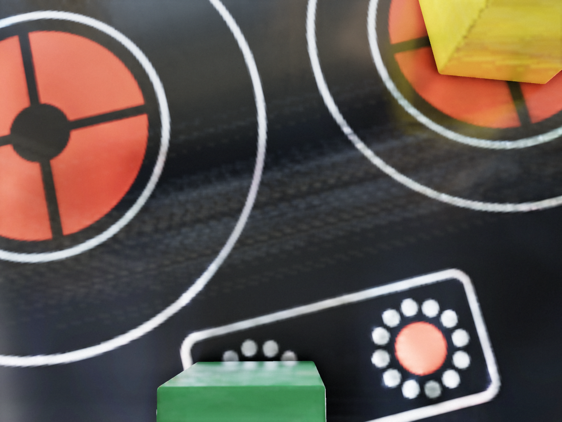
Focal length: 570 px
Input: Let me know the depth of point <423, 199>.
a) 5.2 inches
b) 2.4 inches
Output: a
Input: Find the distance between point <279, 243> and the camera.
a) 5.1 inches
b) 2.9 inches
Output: a
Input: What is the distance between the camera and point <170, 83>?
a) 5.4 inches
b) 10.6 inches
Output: a
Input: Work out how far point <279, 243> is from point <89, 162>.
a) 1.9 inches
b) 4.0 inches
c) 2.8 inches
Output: a
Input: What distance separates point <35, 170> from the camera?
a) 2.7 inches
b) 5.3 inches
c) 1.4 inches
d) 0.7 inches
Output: b
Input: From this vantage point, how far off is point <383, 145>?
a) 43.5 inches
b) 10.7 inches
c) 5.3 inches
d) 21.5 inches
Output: c
